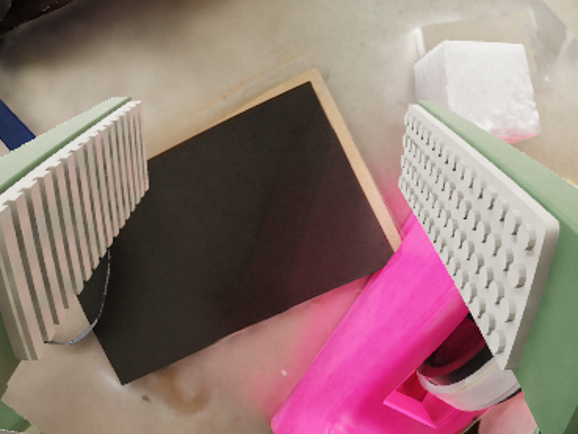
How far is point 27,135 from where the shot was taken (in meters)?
0.254

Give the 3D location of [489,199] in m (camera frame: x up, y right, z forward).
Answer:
(0.003, 0.028, 0.065)

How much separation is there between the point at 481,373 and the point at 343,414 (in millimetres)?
76

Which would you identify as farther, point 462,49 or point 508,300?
point 462,49

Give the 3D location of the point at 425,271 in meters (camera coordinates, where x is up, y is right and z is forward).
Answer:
(-0.025, 0.063, 0.223)

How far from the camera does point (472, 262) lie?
2.78 inches

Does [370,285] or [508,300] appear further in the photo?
[370,285]

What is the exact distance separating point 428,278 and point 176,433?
0.177 m

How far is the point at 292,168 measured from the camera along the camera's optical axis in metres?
0.273

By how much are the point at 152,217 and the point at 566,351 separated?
0.817 ft

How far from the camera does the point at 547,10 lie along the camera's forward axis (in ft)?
0.912

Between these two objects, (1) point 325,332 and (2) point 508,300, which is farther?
(1) point 325,332

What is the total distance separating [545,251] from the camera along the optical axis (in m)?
0.052

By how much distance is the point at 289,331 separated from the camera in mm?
277

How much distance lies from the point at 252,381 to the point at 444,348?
11.4cm

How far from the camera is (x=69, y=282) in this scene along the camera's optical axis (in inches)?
2.78

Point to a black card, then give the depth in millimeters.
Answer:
(263,237), 272 millimeters

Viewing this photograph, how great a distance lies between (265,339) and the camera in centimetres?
27.7
